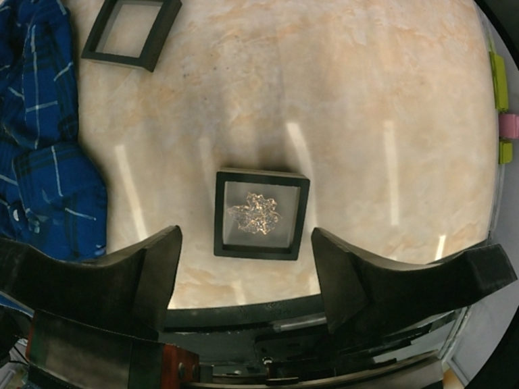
Pick whichever of point [419, 73] and the small lime toy brick @ [507, 148] is closer to the fingertips. Use a full sentence.
=> Between point [419, 73] and the small lime toy brick @ [507, 148], my fingertips are closest to point [419, 73].
How far apart are the fingertips and the long lime toy brick @ [503, 96]? Use a full sentence.
=> The gap from the gripper tips to the long lime toy brick @ [503, 96] is around 36.2 cm.
Looking down from my wrist, is point [411, 29] off to my left?
=> Nope.
Compute the distance along the gripper's forward axis from the finger tips to point [156, 136]. Use a full sentence.
=> Ignoring sideways offset, point [156, 136] is ahead of the fingertips along the gripper's axis by 7.5 cm.
How far away from the viewer does point [411, 29] sit? Use a full sentence.
=> From the viewpoint of this photo, point [411, 29] is 15.7 cm away.
Does point [156, 136] lie on the left-hand or right-hand side of the gripper? Use a full sentence.
=> In the photo, point [156, 136] is found to the left of the gripper.
